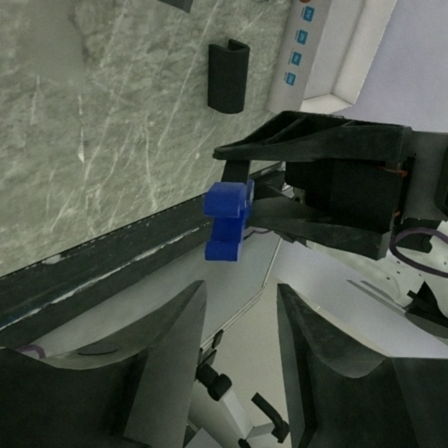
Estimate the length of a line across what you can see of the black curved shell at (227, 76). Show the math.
Real size ≈ 4.9 cm
Edges: (207, 76), (247, 77)
Apparent size = √((247 - 207)² + (77 - 76)²) = 40 px
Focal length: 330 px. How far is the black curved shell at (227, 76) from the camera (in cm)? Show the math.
Distance from the camera = focal length × real size / apparent size = 330 × 4.9 / 40 = 40.4 cm
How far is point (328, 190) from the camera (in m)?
0.26
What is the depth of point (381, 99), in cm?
75.5
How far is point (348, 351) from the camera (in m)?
0.08
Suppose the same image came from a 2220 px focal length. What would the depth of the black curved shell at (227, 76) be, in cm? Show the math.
Distance from the camera = focal length × real size / apparent size = 2220 × 4.9 / 40 = 271.9 cm
